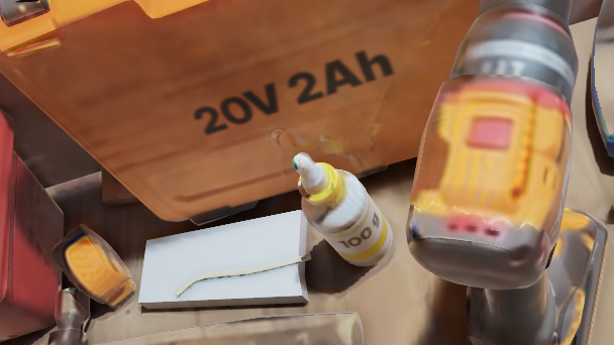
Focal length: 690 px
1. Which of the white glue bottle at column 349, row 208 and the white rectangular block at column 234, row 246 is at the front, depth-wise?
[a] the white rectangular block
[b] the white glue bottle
b
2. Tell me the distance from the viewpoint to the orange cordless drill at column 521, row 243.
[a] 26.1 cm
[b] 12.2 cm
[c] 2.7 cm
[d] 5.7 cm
a
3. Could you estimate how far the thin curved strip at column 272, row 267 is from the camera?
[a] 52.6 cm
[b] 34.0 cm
a
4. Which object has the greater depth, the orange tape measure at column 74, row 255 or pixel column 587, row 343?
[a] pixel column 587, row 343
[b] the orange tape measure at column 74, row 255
b
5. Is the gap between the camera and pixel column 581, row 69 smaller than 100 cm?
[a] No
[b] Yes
b
